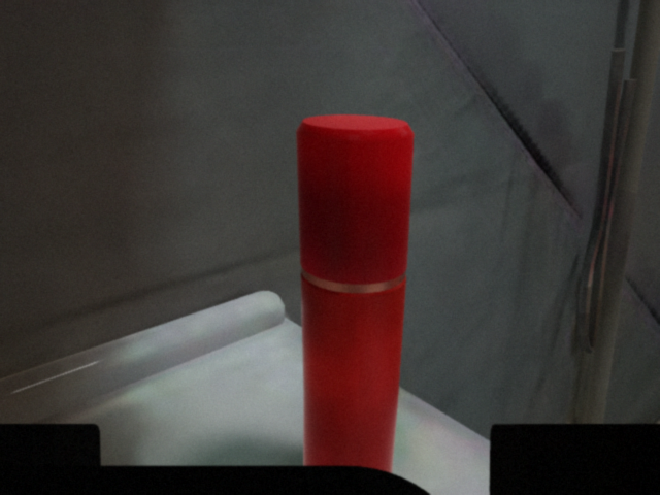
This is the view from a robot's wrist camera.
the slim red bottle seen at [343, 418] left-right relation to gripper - right
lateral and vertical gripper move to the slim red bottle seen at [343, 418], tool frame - right: 0.011 m, then down: 0.023 m
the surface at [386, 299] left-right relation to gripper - right
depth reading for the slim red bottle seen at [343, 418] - 0.184 m
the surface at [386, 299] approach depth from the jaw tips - 0.072 m
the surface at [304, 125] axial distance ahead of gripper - 0.065 m
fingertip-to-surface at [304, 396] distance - 0.097 m
